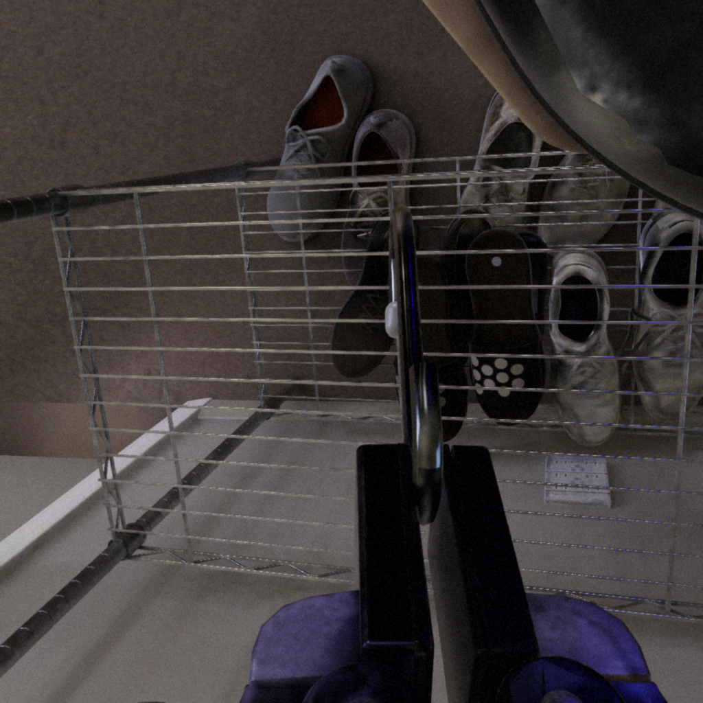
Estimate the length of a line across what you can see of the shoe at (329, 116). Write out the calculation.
True size ≈ 10.5 cm
Edge pixels: (298, 103), (357, 128)
Size in pixels = √((357 − 298)² + (128 − 103)²) = 64 px
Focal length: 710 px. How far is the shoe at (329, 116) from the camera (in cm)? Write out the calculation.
Depth = focal length × true size / size in pixels = 710 × 10.5 / 64 = 116.5 cm
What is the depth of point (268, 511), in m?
0.977
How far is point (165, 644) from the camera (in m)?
0.731
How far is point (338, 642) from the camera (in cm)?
7.6
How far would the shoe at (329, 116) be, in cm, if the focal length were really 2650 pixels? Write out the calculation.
Depth = focal length × true size / size in pixels = 2650 × 10.5 / 64 = 434.8 cm
